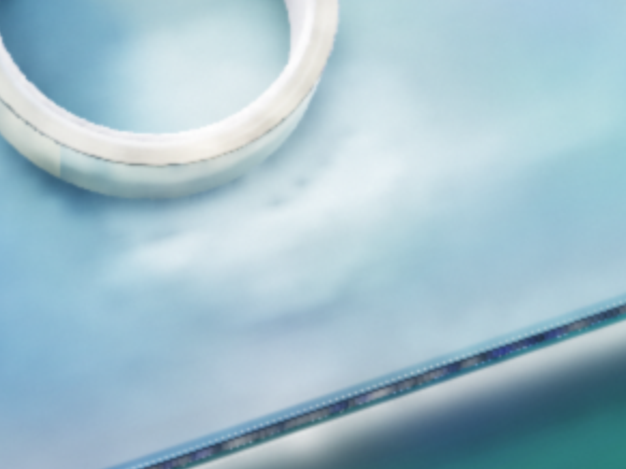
- the surface at (224,306) observed depth: 12 inches
- depth of the surface at (590,20): 13 inches
- the surface at (358,7) farther than the surface at (69,452) by: 2 inches
